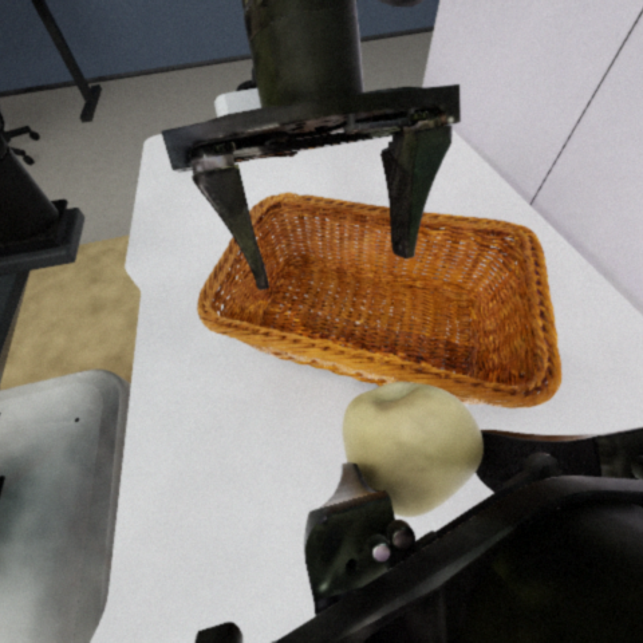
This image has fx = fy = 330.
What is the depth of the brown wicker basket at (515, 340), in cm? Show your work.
Physical size ≈ 29.2 cm
Opposite edges: (209, 275), (555, 321)
Size in pixels = √((555 − 209)² + (321 − 275)²) = 349 px
Distance = focal length × physical size / size in pixels = 330 × 29.2 / 349 = 27.6 cm
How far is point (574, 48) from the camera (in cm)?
38.8
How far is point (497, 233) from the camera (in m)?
0.323
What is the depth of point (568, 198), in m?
0.433
